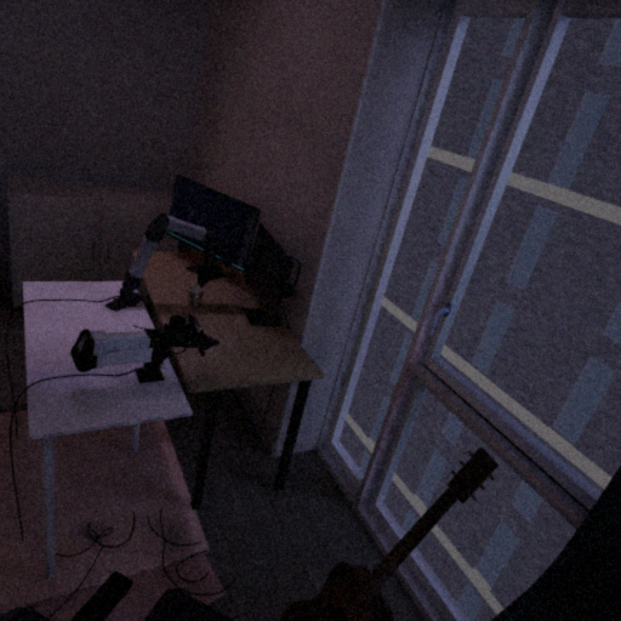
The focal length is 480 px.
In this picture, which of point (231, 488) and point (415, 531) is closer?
point (415, 531)

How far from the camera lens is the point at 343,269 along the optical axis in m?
2.23

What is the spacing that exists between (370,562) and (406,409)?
0.72 metres

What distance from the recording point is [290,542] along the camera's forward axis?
7.110ft

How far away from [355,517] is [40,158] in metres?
3.17

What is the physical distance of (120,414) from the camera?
1604mm

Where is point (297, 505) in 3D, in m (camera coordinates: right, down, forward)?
(-0.063, 0.963, 2.368)

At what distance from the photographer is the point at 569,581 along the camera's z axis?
1346 millimetres

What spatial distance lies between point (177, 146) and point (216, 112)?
0.59 meters

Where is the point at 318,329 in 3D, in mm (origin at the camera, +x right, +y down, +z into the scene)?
(38, 92, 2332)

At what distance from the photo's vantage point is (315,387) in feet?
8.26

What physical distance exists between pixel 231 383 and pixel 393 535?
1095 millimetres

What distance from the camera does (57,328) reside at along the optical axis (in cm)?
197.6

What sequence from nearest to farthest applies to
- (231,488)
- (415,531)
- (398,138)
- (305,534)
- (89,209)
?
(415,531) → (398,138) → (305,534) → (231,488) → (89,209)

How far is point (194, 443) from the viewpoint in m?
2.59

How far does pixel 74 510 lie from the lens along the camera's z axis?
6.778ft

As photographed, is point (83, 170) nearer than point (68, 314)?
No
